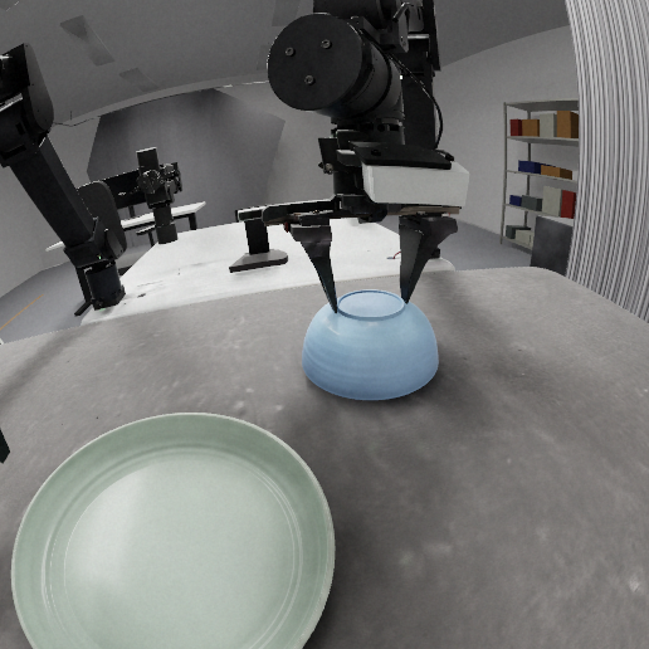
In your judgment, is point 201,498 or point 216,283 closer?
point 201,498

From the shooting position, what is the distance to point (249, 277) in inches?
22.19

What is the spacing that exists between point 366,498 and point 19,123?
501mm

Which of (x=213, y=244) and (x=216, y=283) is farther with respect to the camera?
(x=213, y=244)

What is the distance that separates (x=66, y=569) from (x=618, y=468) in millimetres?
384

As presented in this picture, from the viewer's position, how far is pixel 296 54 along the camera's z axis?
14.0 centimetres

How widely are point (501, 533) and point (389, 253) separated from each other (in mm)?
566

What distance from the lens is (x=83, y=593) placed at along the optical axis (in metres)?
0.106

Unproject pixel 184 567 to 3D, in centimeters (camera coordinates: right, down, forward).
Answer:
(-7.6, 13.1, 13.3)

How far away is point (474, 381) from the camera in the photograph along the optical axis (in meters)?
0.276

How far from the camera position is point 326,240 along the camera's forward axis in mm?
229

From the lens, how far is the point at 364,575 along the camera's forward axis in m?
0.136

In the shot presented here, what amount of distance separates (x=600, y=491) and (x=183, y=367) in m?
0.388

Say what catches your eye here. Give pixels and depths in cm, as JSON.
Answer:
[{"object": "blue bowl", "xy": [395, 335], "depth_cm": 26.1}, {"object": "green plate", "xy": [227, 556], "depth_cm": 14.2}]

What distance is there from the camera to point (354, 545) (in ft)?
0.502

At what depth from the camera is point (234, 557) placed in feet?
0.466

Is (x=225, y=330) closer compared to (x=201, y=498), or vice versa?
(x=201, y=498)

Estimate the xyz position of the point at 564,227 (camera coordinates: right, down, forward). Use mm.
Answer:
(1388, -585, 1521)
